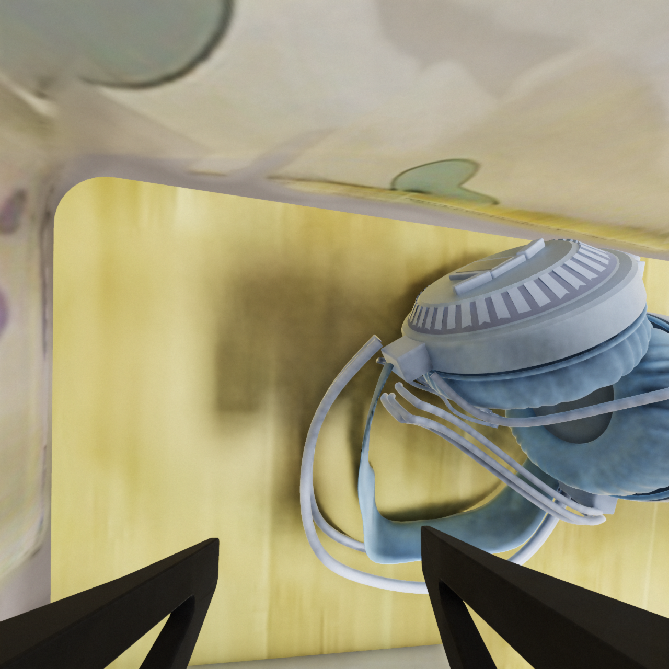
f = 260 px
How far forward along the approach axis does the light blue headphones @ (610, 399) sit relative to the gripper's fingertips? About 35 mm, forward only.
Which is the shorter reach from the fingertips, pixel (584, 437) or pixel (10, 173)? Closer one's pixel (584, 437).
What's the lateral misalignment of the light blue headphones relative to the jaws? 137 mm right or so.
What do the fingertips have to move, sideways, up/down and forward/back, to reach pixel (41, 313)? Approximately 187 mm left, 93 mm up and 75 mm forward.
